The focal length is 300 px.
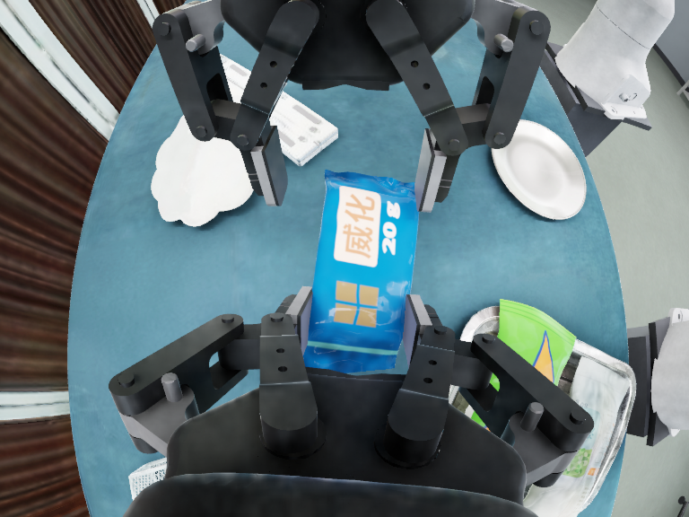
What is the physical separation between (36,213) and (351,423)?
1.600 feet

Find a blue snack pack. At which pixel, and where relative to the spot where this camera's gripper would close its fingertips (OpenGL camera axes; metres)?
(350,298), offset (-0.005, 0.008, 0.008)

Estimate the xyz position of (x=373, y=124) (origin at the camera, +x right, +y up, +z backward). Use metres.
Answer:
(0.033, 0.153, -0.317)

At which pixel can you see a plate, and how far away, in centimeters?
[539, 181], 29.0 centimeters

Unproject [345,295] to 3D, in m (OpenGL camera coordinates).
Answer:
(0.001, -0.018, -0.143)

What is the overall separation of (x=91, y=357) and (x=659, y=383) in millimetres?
698

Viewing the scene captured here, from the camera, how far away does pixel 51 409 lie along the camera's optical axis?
264 millimetres

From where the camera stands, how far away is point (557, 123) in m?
0.316

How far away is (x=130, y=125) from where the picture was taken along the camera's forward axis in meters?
0.347

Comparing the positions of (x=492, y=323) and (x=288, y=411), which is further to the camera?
(x=492, y=323)

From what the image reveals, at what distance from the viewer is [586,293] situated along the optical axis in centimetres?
25.4

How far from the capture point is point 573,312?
25.0 centimetres

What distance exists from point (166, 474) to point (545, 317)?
28.7cm

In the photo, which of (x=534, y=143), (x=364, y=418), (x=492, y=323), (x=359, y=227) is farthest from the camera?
(x=534, y=143)

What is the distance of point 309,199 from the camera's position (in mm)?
294

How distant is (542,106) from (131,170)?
1.897 ft

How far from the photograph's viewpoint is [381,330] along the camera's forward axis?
0.466 ft

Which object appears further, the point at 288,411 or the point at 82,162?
the point at 82,162

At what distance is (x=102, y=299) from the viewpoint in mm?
275
